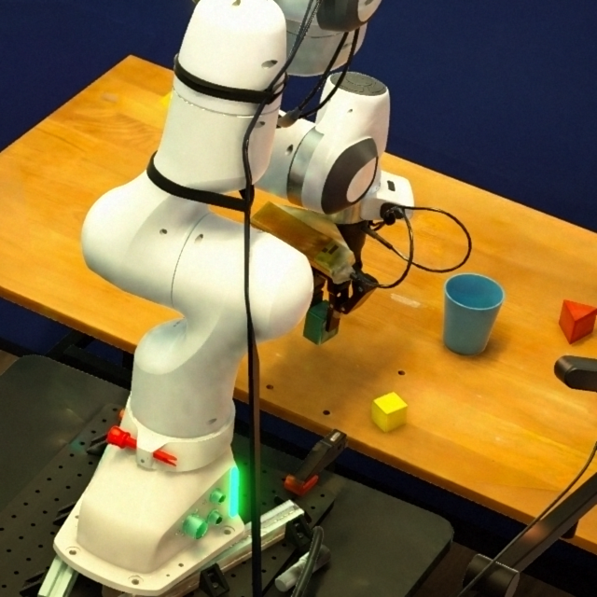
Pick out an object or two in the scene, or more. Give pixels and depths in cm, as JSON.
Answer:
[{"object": "yellow box", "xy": [395, 411], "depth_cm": 285.2}, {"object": "red triangular block", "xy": [584, 321], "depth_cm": 304.2}, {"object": "blue cup", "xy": [479, 298], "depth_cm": 301.7}]

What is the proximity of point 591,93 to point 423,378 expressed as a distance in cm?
62.5

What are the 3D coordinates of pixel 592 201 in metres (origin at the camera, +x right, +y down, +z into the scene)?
(0.433, -0.143, 3.437)

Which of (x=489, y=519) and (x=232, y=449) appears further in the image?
(x=489, y=519)

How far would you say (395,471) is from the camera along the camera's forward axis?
150.66 inches

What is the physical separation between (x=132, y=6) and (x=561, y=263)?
2.947 feet

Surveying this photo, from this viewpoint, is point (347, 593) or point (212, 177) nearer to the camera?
point (212, 177)

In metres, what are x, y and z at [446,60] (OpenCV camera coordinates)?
(0.219, -0.353, 3.460)

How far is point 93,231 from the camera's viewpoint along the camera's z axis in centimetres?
243.0

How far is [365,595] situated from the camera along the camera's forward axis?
2620 mm

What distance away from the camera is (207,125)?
2317mm

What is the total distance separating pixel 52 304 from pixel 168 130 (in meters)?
0.683

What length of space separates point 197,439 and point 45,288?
570mm

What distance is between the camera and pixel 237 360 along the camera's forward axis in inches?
97.11

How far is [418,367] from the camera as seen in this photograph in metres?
2.972

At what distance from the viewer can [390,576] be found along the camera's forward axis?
2650 mm

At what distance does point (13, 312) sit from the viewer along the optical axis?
403.1cm

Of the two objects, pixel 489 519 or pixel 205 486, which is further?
pixel 489 519
